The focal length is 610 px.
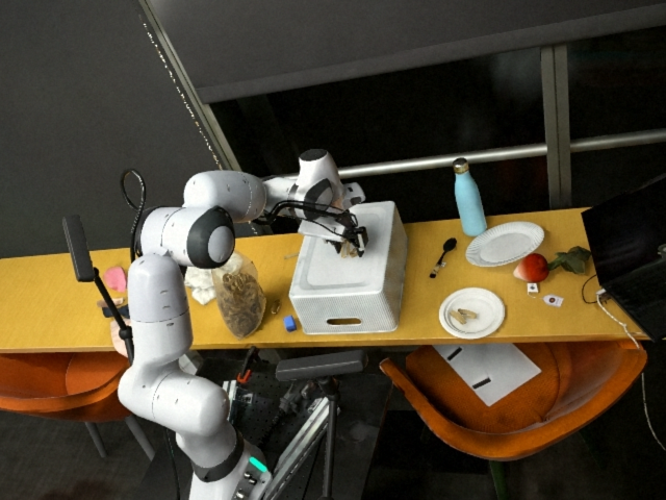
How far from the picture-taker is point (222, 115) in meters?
1.902

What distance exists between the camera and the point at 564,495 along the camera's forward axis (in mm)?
1964

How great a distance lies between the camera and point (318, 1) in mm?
1523

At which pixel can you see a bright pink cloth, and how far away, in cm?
(112, 274), 221.4 cm

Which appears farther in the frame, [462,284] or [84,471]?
[84,471]

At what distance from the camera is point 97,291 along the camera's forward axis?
2.196m

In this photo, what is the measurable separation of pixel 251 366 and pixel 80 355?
99.7 cm

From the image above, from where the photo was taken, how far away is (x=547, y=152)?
5.696 feet

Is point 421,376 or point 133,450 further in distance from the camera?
point 133,450

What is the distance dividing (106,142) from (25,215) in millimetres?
620

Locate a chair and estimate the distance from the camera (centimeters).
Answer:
(502, 430), 169.4 centimeters

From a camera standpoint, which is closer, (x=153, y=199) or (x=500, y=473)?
(x=500, y=473)

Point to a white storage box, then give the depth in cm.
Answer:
[373, 279], 161.9 cm

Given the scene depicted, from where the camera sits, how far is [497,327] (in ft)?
5.167

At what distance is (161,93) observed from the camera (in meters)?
1.820

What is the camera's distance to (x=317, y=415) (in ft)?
4.932

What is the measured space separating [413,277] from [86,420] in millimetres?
1208

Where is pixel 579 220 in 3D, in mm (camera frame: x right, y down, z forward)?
(715, -86, 1763)

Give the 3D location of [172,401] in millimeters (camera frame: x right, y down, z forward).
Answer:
(-305, 287, 1152)

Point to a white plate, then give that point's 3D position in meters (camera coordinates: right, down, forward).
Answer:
[465,299], at (0.368, 0.137, 1.683)

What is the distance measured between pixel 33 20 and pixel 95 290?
3.060 feet
